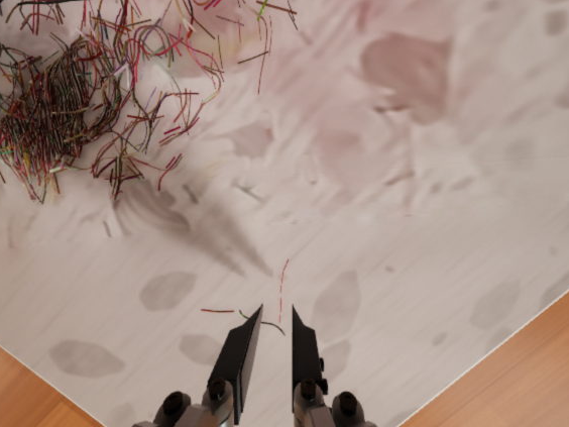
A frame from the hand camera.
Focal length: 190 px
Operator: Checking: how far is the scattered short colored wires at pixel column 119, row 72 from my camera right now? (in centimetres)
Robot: The camera is 13.1 cm from the scattered short colored wires at pixel column 119, row 72.
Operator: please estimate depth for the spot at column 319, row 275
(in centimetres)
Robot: 14.9 cm, roughly.
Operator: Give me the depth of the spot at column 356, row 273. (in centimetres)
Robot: It's 14.7 cm away.
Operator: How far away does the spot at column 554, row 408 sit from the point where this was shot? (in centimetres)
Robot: That's 49.3 cm.
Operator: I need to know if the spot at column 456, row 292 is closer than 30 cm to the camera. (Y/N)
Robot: Y
